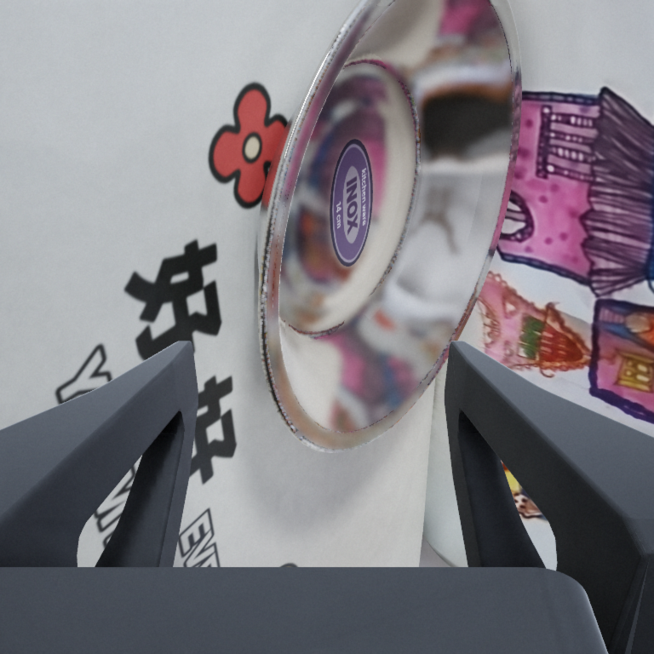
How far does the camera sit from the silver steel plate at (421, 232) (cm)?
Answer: 27.2 cm.
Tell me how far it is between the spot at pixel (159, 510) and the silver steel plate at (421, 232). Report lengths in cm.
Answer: 17.8 cm.
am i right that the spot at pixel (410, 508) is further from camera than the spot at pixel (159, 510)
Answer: Yes.
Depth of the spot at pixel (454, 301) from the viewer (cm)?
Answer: 27.5 cm.
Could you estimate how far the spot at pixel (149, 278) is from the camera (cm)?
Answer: 17.0 cm.
